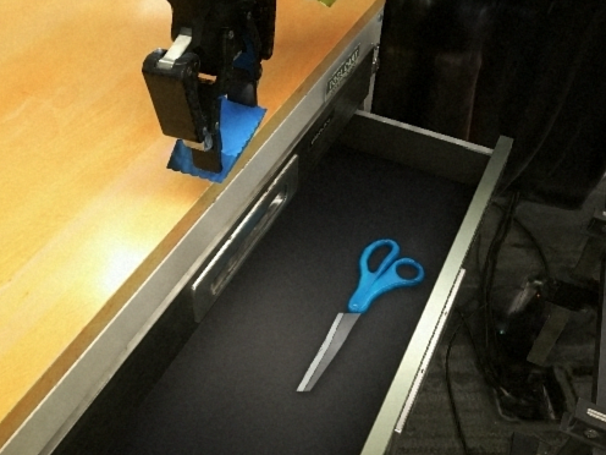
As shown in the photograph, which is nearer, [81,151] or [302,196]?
[81,151]

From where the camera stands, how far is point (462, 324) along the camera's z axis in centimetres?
150.7

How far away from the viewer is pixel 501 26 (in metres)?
1.466

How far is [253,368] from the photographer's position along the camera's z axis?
64.0 cm

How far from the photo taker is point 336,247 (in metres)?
0.758

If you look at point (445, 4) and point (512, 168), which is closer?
point (445, 4)

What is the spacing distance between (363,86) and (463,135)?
0.932m

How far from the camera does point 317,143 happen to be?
0.717 metres

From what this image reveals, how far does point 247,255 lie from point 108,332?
205mm

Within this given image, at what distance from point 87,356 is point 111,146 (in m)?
0.199

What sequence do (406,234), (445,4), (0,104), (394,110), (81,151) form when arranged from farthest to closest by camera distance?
1. (394,110)
2. (445,4)
3. (406,234)
4. (0,104)
5. (81,151)

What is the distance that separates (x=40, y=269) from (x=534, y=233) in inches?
59.73

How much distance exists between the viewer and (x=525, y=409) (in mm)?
1370

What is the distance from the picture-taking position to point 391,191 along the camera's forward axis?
83.0 centimetres

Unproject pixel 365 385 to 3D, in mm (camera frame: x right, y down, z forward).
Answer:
(61, 155, 632)

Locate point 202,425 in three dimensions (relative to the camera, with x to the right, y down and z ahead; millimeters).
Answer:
(-94, 184, 595)

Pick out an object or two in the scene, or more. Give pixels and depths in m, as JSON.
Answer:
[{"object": "blue-handled scissors", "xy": [367, 292], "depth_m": 0.702}]

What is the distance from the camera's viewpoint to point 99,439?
0.479m
